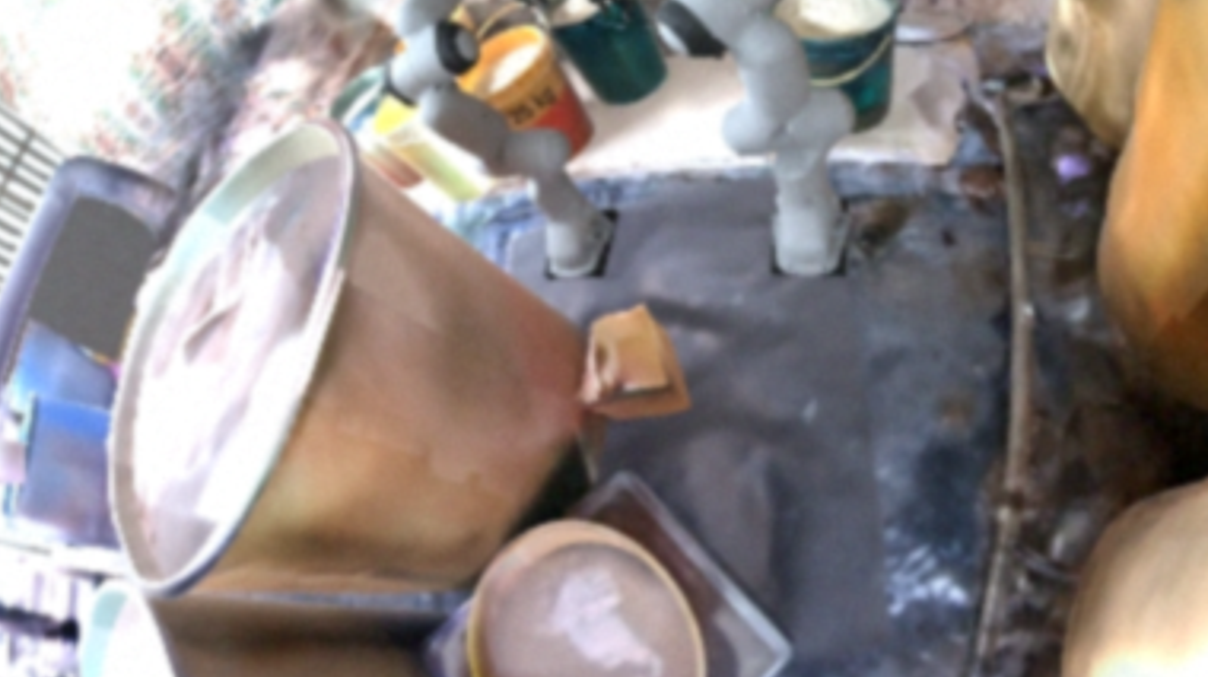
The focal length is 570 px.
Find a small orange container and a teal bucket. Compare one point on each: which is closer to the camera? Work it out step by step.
Small orange container: pixel (643, 357), depth ≈ 131.6 cm
Teal bucket: pixel (869, 93), depth ≈ 118.1 cm
Depths: 118.1 < 131.6
Answer: teal bucket
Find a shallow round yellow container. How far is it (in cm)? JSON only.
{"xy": [602, 646], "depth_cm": 88.7}
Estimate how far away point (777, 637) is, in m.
0.808
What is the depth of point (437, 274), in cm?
79.1
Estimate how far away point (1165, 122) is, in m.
0.491
